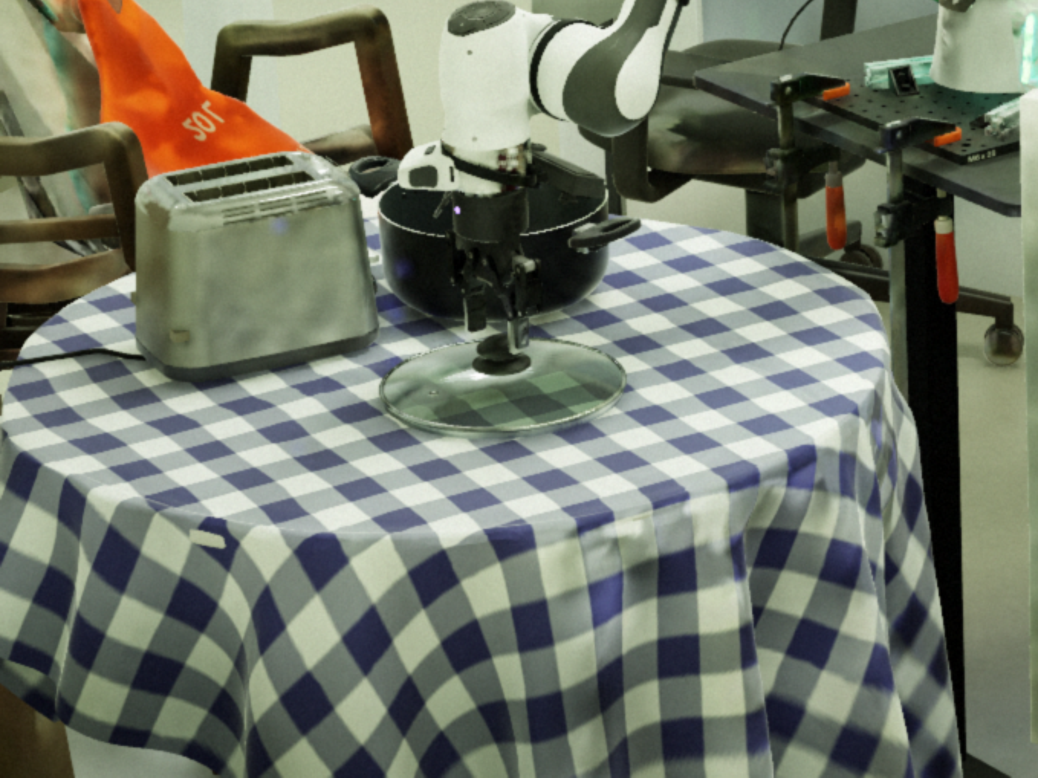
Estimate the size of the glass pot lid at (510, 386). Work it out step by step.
Real span ≈ 24.7 cm
Opposite edges: (379, 386), (625, 386)
Apparent span = 625 - 379 = 246 px
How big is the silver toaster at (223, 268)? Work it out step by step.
Real span ≈ 24.0 cm
Opposite edges: (136, 285), (366, 243)
Apparent span = sqrt((366 - 136)^2 + (285 - 243)^2) = 234 px
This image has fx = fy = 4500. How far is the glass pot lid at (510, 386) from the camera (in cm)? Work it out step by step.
Depth = focal length * real span / apparent span = 4500 * 24.7 / 246 = 451.8 cm
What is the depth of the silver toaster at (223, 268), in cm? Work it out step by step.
Depth = focal length * real span / apparent span = 4500 * 24.0 / 234 = 461.5 cm
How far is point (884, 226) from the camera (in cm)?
474.9
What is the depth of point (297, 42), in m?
5.64
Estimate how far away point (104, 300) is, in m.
4.81
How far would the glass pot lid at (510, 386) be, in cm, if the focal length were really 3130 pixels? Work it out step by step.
Depth = focal length * real span / apparent span = 3130 * 24.7 / 246 = 314.3 cm
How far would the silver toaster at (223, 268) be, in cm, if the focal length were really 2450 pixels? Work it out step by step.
Depth = focal length * real span / apparent span = 2450 * 24.0 / 234 = 251.3 cm
